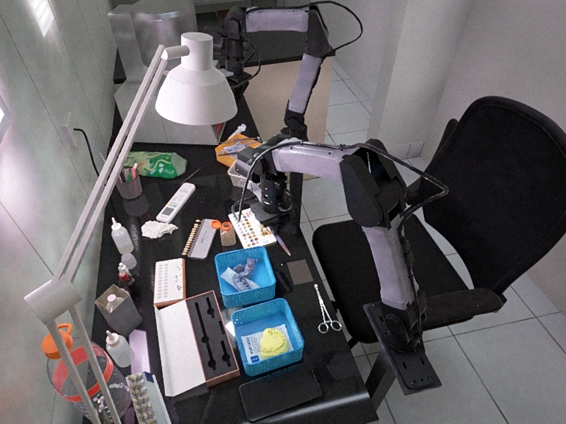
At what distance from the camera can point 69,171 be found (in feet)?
3.401

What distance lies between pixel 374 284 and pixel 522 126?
2.060 feet

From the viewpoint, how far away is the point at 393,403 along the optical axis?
58.56 inches

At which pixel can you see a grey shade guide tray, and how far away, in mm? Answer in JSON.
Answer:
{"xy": [194, 252], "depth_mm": 1020}

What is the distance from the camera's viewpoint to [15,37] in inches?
32.84

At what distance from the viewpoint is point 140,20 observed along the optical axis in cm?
113.3

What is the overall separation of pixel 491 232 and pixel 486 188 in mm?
142

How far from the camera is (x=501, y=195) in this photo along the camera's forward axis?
3.857ft

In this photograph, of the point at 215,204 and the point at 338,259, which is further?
the point at 338,259

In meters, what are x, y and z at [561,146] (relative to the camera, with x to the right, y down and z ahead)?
(0.670, -0.158, 0.953)

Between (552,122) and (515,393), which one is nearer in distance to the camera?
(552,122)

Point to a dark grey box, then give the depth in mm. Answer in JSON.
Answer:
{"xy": [119, 318], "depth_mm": 800}

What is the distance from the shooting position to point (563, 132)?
0.962 meters

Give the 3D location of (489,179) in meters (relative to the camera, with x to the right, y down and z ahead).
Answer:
(0.641, -0.100, 1.213)

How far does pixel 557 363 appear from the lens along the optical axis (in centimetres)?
162.4

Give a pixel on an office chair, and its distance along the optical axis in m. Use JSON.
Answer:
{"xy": [494, 224], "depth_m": 1.184}

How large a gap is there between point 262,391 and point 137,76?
1.129 m

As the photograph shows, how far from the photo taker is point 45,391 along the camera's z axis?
27.47 inches

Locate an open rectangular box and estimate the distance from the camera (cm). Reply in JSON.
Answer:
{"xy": [180, 325], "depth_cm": 84.9}

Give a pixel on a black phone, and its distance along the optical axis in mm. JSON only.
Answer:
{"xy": [292, 385], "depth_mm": 780}

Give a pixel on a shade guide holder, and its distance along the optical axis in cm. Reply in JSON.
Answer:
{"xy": [142, 392], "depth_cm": 70.8}

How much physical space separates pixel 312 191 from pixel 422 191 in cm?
96.7

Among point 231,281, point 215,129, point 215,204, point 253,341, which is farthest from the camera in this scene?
point 215,129
